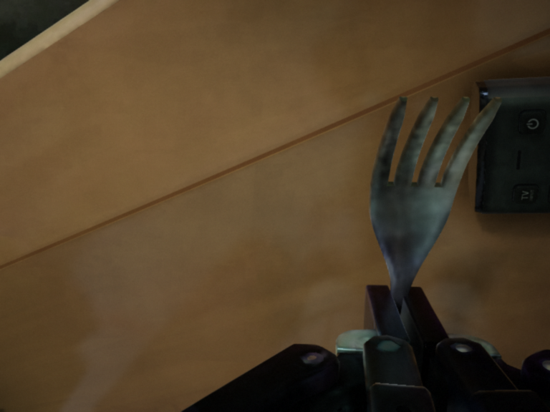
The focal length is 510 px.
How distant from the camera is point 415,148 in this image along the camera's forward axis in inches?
4.70

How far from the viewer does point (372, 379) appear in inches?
4.23

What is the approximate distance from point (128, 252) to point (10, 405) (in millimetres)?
183

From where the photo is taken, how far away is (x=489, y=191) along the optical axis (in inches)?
7.37

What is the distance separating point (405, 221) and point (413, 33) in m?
0.082

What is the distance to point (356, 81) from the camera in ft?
0.653

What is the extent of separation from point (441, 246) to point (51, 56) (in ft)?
0.622

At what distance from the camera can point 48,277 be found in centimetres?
28.5

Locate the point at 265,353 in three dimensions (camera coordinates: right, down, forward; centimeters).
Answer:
(-0.5, 8.2, 28.4)

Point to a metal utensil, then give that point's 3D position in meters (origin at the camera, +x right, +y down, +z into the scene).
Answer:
(400, 236), at (0.036, 0.009, 0.145)

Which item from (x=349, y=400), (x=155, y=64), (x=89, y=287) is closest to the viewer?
(x=349, y=400)

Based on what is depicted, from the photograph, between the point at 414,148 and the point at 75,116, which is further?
the point at 75,116

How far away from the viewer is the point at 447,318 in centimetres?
24.9

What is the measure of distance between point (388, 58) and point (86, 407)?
29.5 cm

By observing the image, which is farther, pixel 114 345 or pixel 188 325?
pixel 114 345

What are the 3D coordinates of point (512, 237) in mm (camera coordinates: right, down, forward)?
(103, 13, 221)

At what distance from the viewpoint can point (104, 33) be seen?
0.683ft

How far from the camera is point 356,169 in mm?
218
